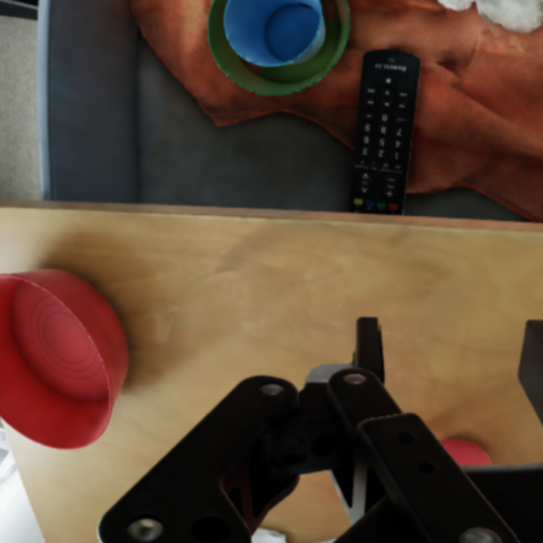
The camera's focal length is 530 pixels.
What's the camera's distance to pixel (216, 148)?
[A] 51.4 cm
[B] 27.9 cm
A
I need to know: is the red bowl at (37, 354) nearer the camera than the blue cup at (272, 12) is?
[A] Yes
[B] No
A
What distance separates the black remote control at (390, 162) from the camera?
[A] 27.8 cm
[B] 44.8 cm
B
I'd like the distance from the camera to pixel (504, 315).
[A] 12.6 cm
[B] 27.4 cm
B
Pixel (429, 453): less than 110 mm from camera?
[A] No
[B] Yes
B
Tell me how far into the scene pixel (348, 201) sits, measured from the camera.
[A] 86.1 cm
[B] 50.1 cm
B
